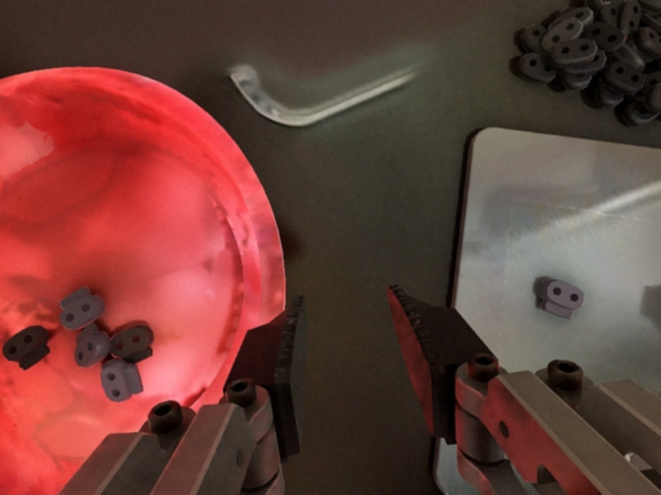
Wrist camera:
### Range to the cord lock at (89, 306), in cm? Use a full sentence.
The cord lock at (89, 306) lies at roughly 19.3 centimetres from the camera.

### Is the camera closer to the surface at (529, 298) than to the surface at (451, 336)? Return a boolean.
false

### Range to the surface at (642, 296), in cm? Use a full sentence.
The surface at (642, 296) appears at a camera distance of 19.6 centimetres.

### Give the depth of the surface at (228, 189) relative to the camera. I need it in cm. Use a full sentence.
The surface at (228, 189) is at a depth of 19.4 centimetres.

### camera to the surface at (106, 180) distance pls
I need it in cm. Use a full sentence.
Looking through the camera, the surface at (106, 180) is about 20.5 centimetres away.

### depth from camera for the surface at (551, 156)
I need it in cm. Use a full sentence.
The range from the camera to the surface at (551, 156) is 20.6 centimetres.

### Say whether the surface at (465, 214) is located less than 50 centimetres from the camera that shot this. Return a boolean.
true

